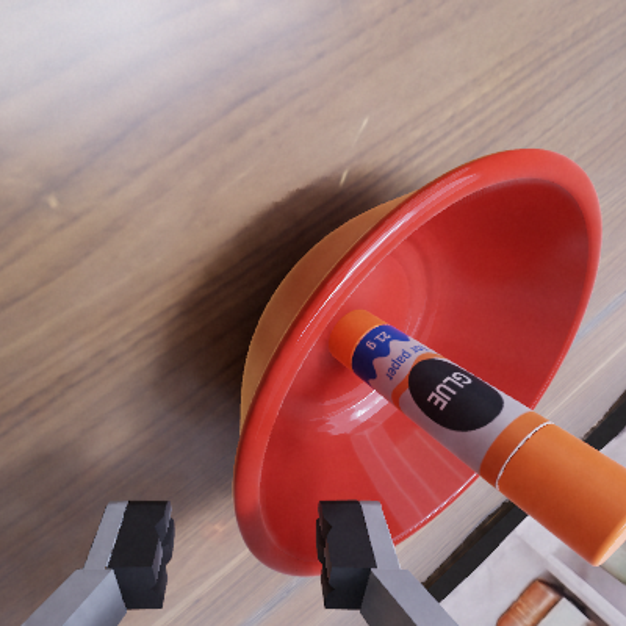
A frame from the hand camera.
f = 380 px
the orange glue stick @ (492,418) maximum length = 8 cm
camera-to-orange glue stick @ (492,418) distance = 11 cm
